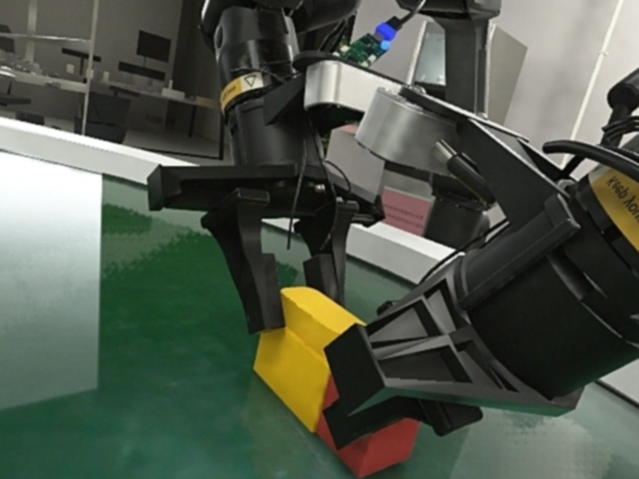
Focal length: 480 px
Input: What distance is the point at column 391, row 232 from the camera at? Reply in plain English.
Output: 23.6 inches, roughly.
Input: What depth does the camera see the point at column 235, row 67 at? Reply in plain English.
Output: Around 11.8 inches.
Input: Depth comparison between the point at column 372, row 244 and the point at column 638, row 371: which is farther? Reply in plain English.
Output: The point at column 372, row 244 is the farther one.
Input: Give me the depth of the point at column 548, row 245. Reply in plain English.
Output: Roughly 5.6 inches from the viewpoint.
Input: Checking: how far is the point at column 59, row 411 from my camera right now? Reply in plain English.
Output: 8.7 inches from the camera.
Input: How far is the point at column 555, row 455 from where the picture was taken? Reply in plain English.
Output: 10.9 inches, roughly.
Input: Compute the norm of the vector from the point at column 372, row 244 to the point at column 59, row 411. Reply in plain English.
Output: Looks like 15.6 inches.
